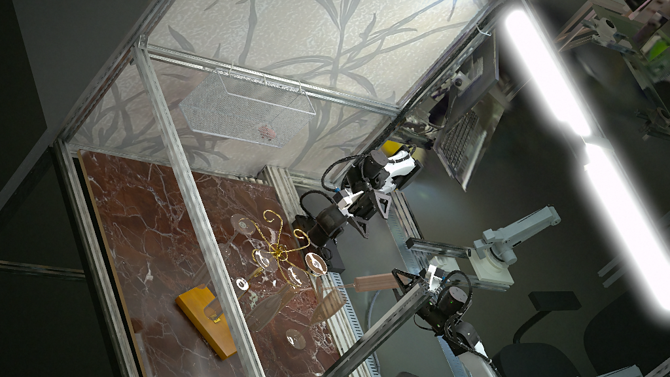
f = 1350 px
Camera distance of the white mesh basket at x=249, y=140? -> About 398 cm from the camera.
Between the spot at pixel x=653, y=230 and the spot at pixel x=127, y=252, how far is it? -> Around 140 cm.
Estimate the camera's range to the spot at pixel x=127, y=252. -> Its depth is about 365 cm.
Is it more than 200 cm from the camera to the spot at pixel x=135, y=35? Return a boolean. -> True
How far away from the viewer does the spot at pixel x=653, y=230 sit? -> About 352 cm from the camera.
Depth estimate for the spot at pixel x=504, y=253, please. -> That's 458 cm.
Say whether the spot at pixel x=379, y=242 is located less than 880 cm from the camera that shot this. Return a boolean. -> True
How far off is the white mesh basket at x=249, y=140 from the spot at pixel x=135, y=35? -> approx 54 cm
